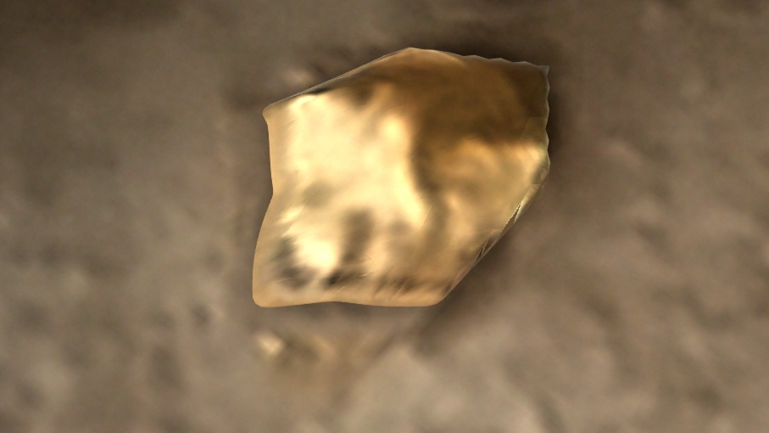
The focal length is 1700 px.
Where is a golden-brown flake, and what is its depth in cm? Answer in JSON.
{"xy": [408, 139], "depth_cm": 29.3}
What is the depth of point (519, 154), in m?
0.289
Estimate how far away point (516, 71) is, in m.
0.296
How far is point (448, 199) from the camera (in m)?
0.286
